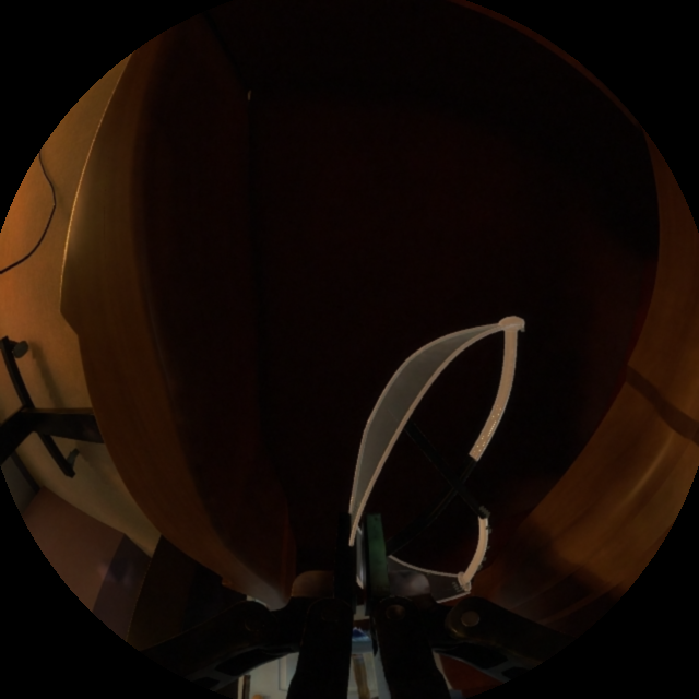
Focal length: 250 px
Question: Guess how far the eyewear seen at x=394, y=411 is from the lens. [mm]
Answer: about 78 millimeters

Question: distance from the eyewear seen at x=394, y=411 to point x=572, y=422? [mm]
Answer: about 244 millimeters

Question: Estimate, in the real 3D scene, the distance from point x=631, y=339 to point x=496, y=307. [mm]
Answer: about 219 millimeters

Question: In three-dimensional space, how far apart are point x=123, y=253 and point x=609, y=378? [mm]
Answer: about 354 millimeters

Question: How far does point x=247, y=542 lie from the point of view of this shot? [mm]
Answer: about 91 millimeters

